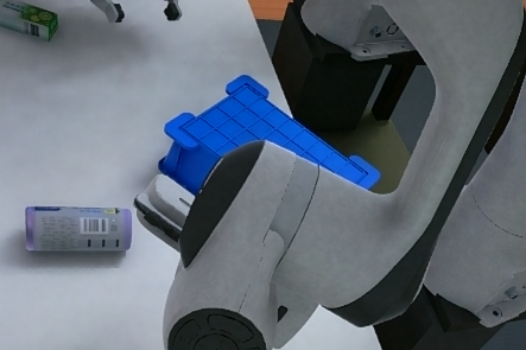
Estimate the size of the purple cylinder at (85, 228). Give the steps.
True size ≈ 11.0 cm
Opposite edges: (26, 228), (131, 228)
Size in pixels = 131 - 26 = 105 px
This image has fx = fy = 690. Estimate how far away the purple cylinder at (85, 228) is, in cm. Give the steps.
Distance = focal length * true size / size in pixels = 690 * 11.0 / 105 = 72.3 cm
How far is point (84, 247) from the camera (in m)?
0.770
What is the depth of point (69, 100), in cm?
91.4
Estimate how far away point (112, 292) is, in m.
0.773
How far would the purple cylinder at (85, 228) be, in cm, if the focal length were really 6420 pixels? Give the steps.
Distance = focal length * true size / size in pixels = 6420 * 11.0 / 105 = 672.6 cm
